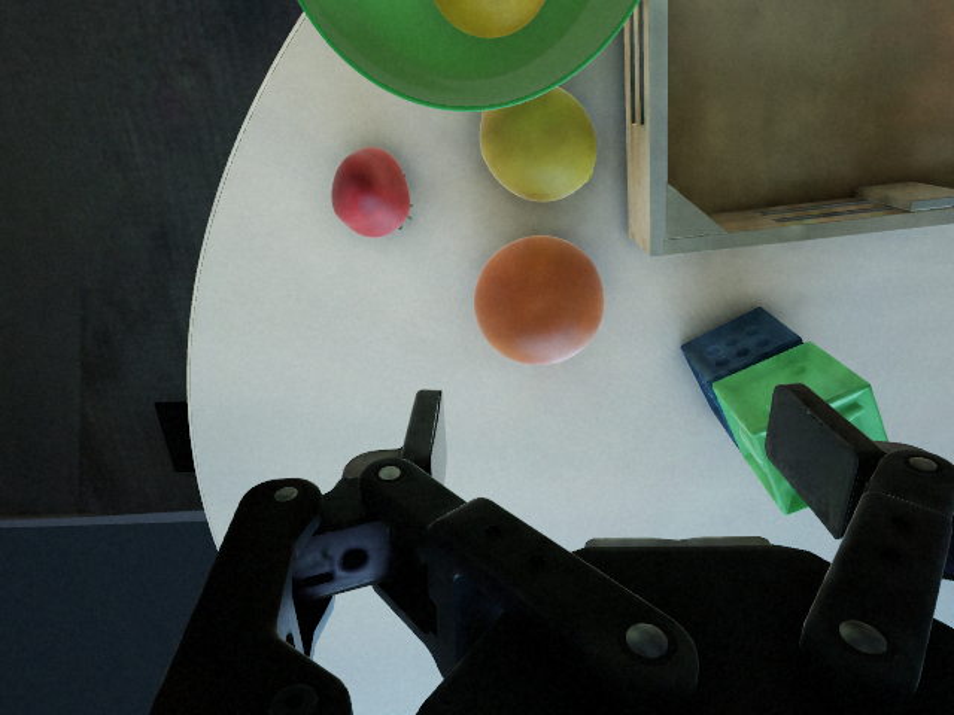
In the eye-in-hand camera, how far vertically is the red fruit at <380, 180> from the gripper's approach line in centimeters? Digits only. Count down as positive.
-4.7
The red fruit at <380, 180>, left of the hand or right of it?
left
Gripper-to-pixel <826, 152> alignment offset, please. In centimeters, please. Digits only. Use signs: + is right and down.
(15.2, -5.8)
